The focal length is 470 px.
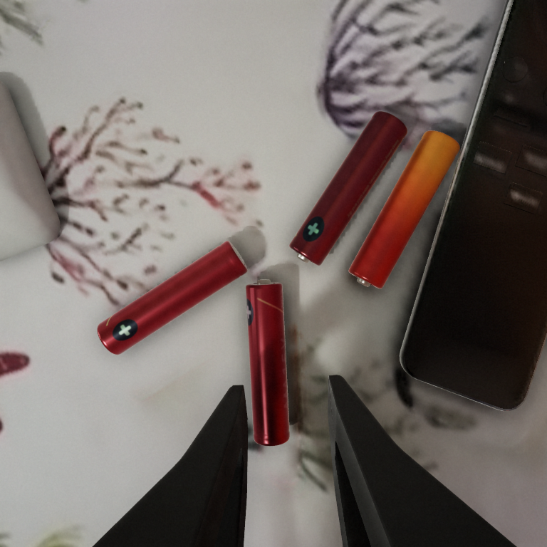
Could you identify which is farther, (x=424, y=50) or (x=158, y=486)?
(x=424, y=50)

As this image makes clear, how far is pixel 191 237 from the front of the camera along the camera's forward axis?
0.436ft

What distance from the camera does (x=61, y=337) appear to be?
0.442ft

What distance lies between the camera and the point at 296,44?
5.12 inches

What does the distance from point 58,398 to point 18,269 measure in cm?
3.9

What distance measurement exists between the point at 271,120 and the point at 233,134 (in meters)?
0.011

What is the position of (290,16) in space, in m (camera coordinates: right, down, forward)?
(0.005, -0.071, 0.130)

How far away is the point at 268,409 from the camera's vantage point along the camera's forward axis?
0.405 feet

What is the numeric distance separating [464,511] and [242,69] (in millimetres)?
117

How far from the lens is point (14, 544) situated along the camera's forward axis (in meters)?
0.138

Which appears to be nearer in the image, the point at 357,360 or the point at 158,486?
the point at 158,486

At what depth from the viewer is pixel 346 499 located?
96mm

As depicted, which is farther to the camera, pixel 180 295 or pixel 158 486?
pixel 180 295

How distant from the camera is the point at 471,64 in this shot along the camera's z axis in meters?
0.130

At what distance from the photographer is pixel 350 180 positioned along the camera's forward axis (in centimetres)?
12.1

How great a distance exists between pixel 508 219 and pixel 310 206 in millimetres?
52

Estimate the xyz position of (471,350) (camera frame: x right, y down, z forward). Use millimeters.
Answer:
(53, 20, 124)

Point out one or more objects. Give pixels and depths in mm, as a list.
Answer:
- orange battery [412,180]: 121 mm
- dark red battery [326,231]: 121 mm
